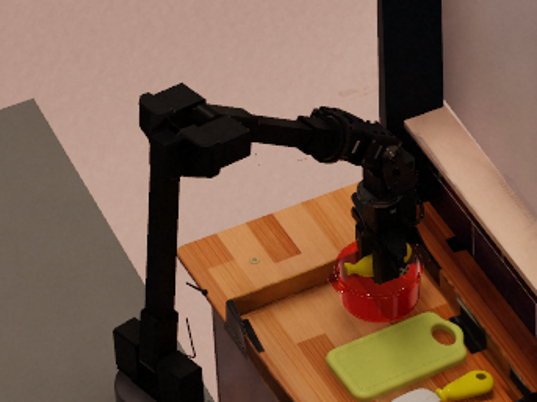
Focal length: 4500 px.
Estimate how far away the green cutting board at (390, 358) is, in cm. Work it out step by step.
Physical size ≈ 13.9 cm
Edge pixels: (338, 380), (461, 330)
Size in pixels = √((461 − 338)² + (380 − 330)²) = 133 px
Depth = focal length × physical size ÷ size in pixels = 4500 × 13.9 ÷ 133 = 470.3 cm
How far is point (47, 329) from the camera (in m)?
4.513
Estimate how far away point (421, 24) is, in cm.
448.6
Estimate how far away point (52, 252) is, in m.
4.594
